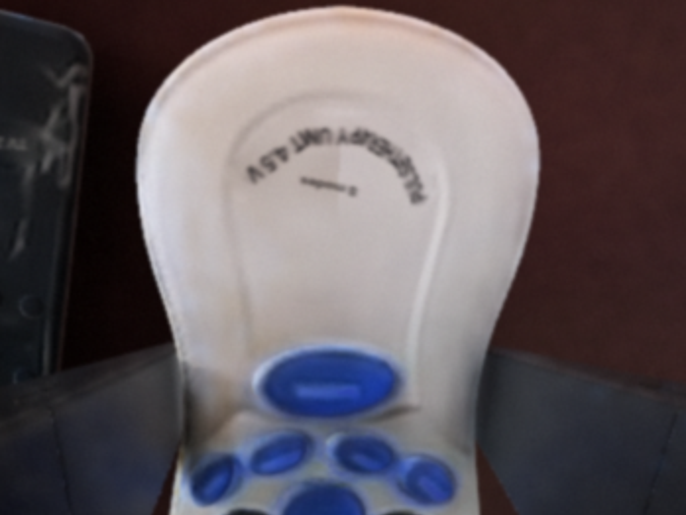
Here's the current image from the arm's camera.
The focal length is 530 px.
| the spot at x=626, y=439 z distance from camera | 2.6 in |
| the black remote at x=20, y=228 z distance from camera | 4.8 in |
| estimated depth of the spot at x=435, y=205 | 3.2 in |
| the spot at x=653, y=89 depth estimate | 5.8 in |
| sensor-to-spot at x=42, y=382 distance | 2.5 in |
